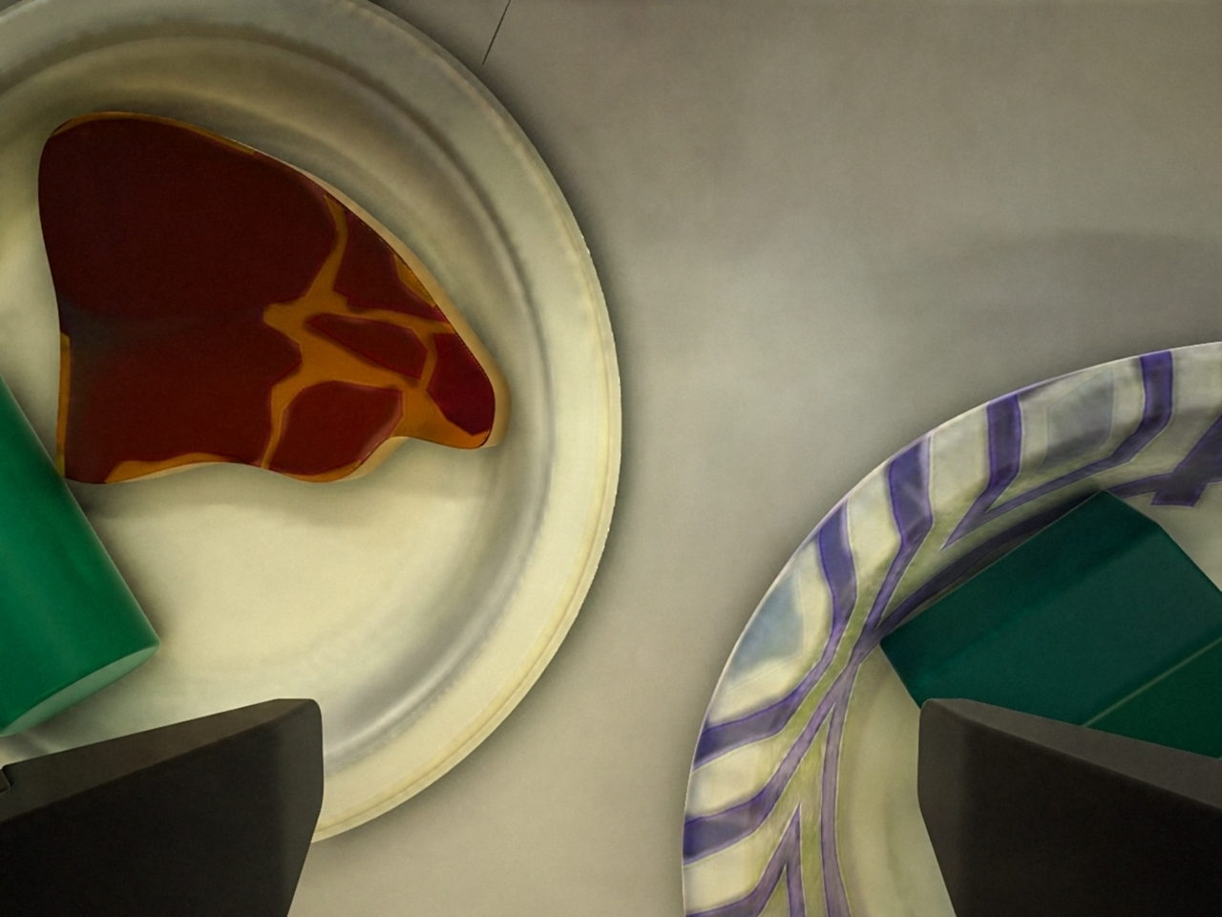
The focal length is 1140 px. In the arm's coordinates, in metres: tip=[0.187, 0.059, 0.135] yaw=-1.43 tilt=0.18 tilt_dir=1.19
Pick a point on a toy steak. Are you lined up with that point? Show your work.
Toy steak: pixel (279, 319)
Spot straight below the gripper: (695, 611)
Gap right in the picture ~ -0.069 m
Gap up in the picture ~ 0.050 m
Picture right, in the arm's axes = (cos(yaw), sin(yaw)) = (cos(-1.43), sin(-1.43)) = (0.140, -0.990)
Picture up, in the arm's axes = (-sin(yaw), cos(yaw)) = (0.990, 0.140)
Move = gap right * picture right + gap up * picture up = -0.069 * (0.140, -0.990) + 0.050 * (0.990, 0.140) = (0.040, 0.075) m
Target = tip + move = (0.187, 0.059) + (0.040, 0.075) = (0.227, 0.134) m
Length of the move = sqrt(0.040**2 + 0.075**2) = 0.085 m
Lined up (within 0.02 m)? 0.085 >= 0.02, so no
